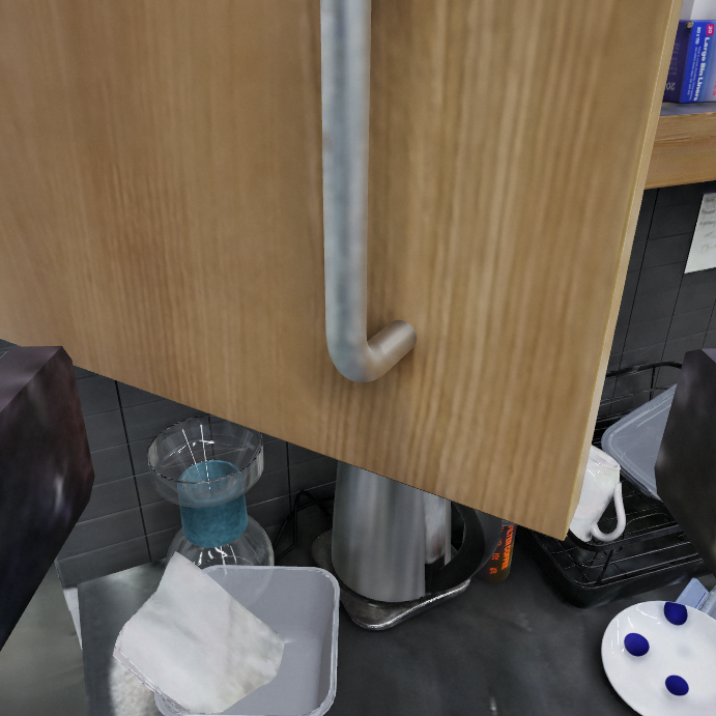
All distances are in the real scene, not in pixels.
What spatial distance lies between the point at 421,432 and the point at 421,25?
0.107 metres

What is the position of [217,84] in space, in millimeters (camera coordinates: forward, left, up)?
(173, 39, 75)

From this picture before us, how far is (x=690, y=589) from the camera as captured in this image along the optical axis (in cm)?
77.9

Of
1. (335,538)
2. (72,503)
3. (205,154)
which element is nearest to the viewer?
(72,503)

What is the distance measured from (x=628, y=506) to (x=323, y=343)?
0.859 metres

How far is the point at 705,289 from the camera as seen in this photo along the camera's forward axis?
1080 mm

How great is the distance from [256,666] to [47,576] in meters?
0.494

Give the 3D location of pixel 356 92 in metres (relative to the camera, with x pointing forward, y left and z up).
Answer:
(0.120, 0.000, 0.050)

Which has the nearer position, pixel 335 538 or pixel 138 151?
pixel 138 151

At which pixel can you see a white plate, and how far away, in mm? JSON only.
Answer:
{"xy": [684, 667], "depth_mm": 688}

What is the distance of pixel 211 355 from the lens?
8.69 inches

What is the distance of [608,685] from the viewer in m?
0.695

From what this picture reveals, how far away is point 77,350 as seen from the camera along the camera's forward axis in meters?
0.261

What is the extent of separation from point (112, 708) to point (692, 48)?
840 mm

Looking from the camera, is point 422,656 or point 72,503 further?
point 422,656

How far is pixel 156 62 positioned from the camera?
18.0cm

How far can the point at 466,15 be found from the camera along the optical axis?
135 millimetres

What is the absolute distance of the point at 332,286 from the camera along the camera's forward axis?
139 millimetres

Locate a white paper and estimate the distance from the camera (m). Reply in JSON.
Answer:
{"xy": [203, 662], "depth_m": 0.614}
